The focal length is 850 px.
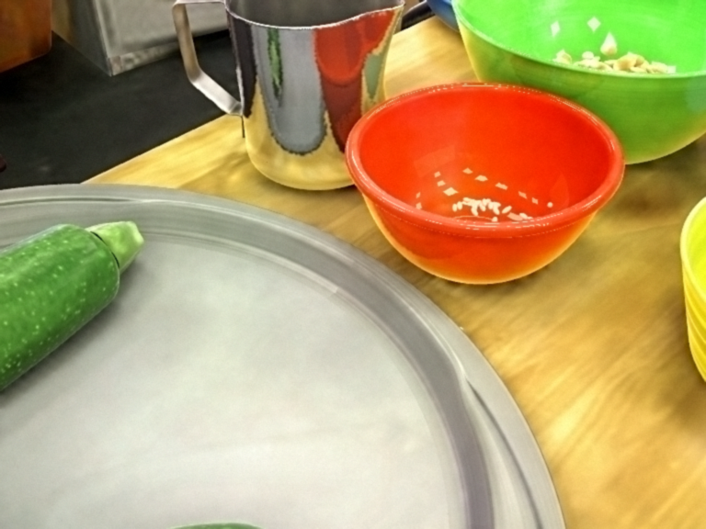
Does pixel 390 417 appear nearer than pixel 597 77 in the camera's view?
Yes

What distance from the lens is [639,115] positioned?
368 millimetres

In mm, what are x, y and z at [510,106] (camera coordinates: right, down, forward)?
(71, -71, 380)

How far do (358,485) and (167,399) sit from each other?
0.08 metres

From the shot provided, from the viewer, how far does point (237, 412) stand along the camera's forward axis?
30.2 cm

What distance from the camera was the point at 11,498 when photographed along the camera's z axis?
0.28 meters

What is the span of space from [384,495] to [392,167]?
6.23 inches

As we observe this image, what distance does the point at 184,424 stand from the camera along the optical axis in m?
0.30

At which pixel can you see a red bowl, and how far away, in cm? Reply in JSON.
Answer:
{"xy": [498, 197], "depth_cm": 39.1}

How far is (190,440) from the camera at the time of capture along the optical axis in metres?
0.29

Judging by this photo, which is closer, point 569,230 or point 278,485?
point 278,485

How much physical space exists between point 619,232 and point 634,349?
0.241 ft

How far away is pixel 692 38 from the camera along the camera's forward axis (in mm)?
456

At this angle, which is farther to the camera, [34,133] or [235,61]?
[34,133]

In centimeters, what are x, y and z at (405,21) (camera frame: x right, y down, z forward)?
(6.7, -30.7, 106.8)

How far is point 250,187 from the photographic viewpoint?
41.4cm

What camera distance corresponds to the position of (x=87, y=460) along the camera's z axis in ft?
0.94

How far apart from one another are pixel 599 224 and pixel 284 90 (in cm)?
15.5
